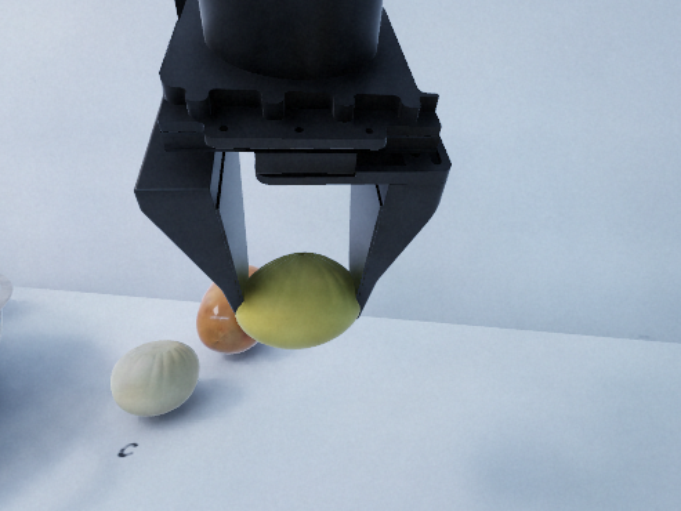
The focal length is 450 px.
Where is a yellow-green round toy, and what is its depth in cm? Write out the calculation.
Pixel: (312, 315)
Edges: (236, 317), (353, 286)
Apparent size = √((353 - 236)² + (317 - 286)²) = 121 px
Actual size ≈ 4.7 cm
Distance = focal length · actual size / apparent size = 450 · 4.7 / 121 = 17.5 cm
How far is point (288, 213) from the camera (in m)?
0.436
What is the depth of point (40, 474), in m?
0.245
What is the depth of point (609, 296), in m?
0.386
